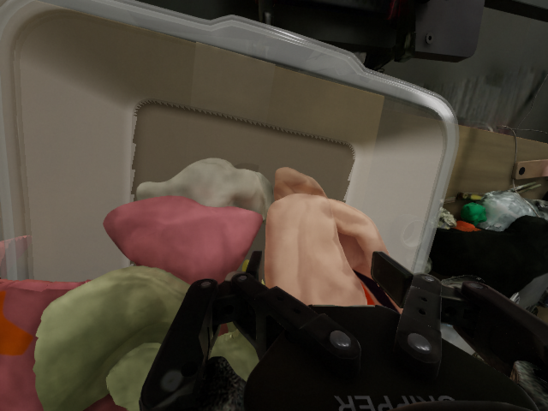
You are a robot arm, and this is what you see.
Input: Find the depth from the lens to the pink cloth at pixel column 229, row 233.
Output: 5.9 inches
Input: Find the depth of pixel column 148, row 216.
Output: 5.2 inches
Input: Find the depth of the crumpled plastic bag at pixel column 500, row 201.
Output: 23.4 inches
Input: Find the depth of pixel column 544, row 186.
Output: 27.5 inches
